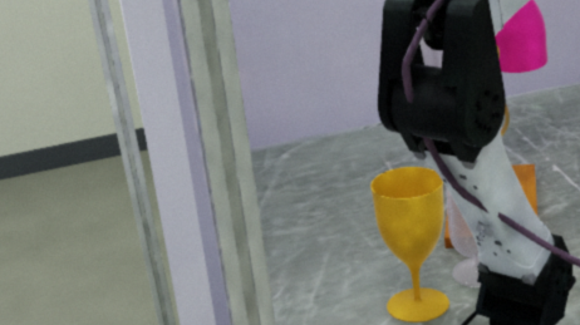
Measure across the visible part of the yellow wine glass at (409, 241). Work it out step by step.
Actual size: about 18.4 cm
Edges: (405, 167), (414, 322)
Apparent size = sqrt((414 - 405)^2 + (322 - 167)^2) = 155 px
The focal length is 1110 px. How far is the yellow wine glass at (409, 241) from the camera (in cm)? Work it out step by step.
Distance = focal length * actual size / apparent size = 1110 * 18.4 / 155 = 131.8 cm
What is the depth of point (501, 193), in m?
1.020
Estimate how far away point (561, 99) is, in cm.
184.8
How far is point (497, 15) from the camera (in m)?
0.949
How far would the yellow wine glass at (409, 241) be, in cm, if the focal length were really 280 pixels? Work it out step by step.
Distance = focal length * actual size / apparent size = 280 * 18.4 / 155 = 33.2 cm
